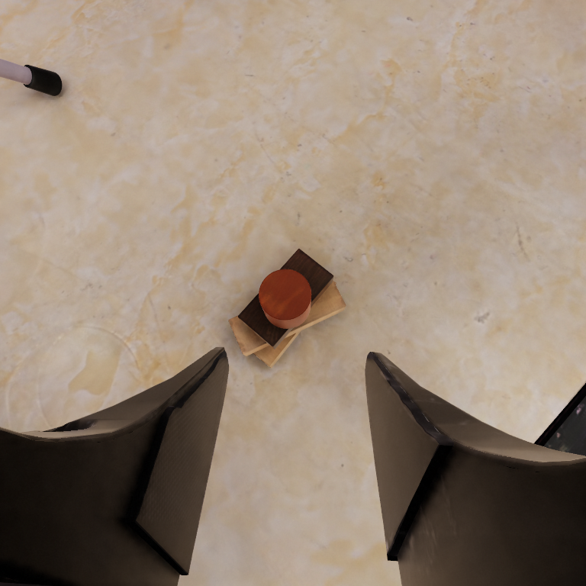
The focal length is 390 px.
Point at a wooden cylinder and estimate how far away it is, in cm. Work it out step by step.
Pixel: (281, 291)
Edge pixels: (259, 299), (311, 299)
Size in the image = 311 - 259 = 52 px
Actual size ≈ 2.9 cm
Distance from the camera = focal length · actual size / size in the image = 390 · 2.9 / 52 = 21.8 cm
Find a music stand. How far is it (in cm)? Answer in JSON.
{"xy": [8, 72], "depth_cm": 30.9}
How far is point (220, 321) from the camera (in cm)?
29.3
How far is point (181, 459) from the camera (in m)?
0.097
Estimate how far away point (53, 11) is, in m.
0.377
